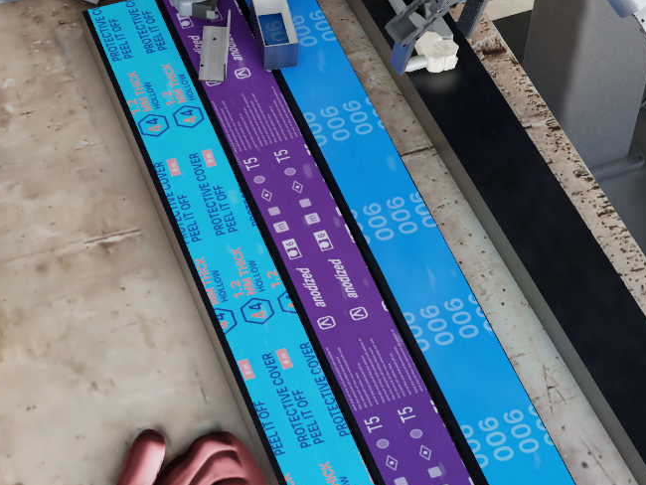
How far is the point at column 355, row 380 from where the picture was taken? 7.0 feet
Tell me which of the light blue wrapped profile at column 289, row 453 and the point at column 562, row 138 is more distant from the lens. the point at column 562, row 138
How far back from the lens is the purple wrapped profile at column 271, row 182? 7.6 feet
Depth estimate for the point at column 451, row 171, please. 7.8 feet
